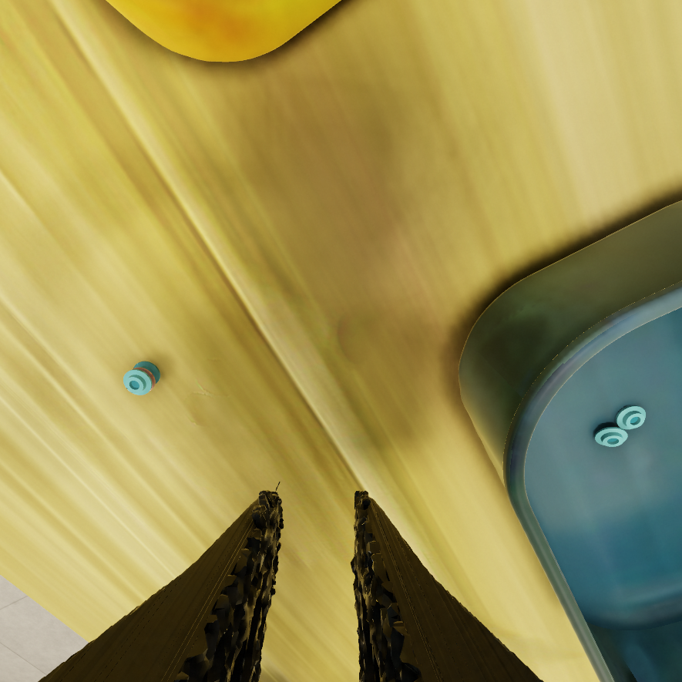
> What is the distance between the camera and the surface at <542, 280>, in m? Digits only.
0.12
> From the camera, how far is the surface at <623, 573>, in m? Digits only.
0.19
> depth of the surface at <500, 435>
[m] Digits only.
0.11
> Please give distance of the surface at <500, 435> from the surface at <542, 280>. [m] Digits only.
0.06
> closer to camera: the surface at <500, 646> or the surface at <572, 350>?
surface at <500, 646>
> Quick one: depth of the surface at <485, 333>, in m? Digits only.
0.13
> In this image, is the surface at <652, 254> over 0.2 metres away from the camera? (yes/no)
no
